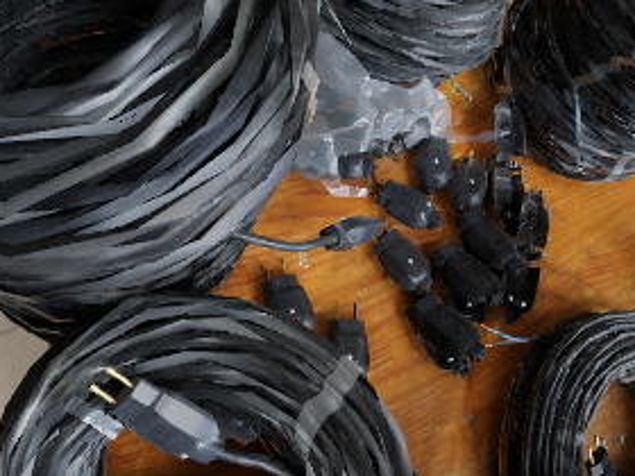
the black cable coil at (556,461) distance from viewpoint ... 44.1 centimetres
the black plugs at (427,155) distance from viewpoint ... 60.4 centimetres
point (552,100) distance from viewpoint ... 59.6 centimetres
point (339,468) distance from viewpoint ... 32.4 centimetres
point (559,357) distance from viewpoint ... 49.5 centimetres
point (470,153) distance from viewpoint ... 63.5 centimetres
point (377,252) camera range ... 56.0 centimetres
depth at point (261,114) ... 24.8 centimetres
